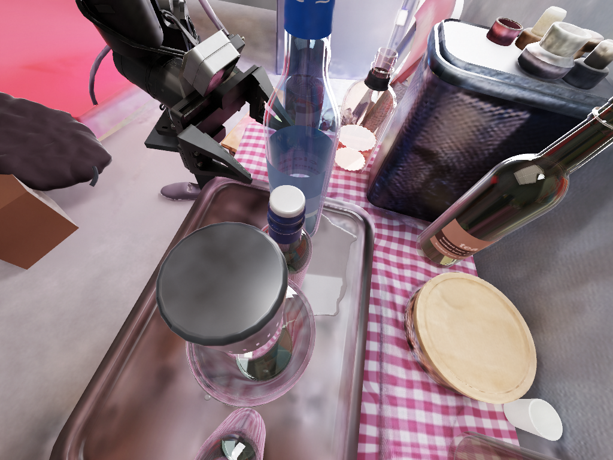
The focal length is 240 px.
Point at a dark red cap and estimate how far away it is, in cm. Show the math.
Pixel: (511, 29)
Opposite edges: (492, 24), (514, 39)
Apparent span = √((514 - 492)² + (39 - 24)²) = 27 px
True span ≈ 3.0 cm
Distance = focal length × true span / apparent span = 240 × 3.0 / 27 = 26.7 cm
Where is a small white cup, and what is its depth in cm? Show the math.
Pixel: (517, 412)
Opposite edges: (528, 431), (540, 399)
Apparent span = √((540 - 528)² + (431 - 399)²) = 34 px
True span ≈ 4.0 cm
Distance = focal length × true span / apparent span = 240 × 4.0 / 34 = 28.2 cm
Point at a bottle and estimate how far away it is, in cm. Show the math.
Pixel: (481, 208)
Opposite edges: (506, 159), (539, 216)
Apparent span = √((539 - 506)² + (216 - 159)²) = 66 px
True span ≈ 7.1 cm
Distance = focal length × true span / apparent span = 240 × 7.1 / 66 = 25.8 cm
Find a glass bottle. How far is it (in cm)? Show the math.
Pixel: (354, 154)
Opposite edges: (343, 98), (390, 121)
Apparent span = √((390 - 343)² + (121 - 98)²) = 52 px
True span ≈ 8.7 cm
Distance = focal length × true span / apparent span = 240 × 8.7 / 52 = 40.2 cm
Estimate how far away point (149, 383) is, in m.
0.27
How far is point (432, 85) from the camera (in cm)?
26.8
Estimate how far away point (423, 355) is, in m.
0.30
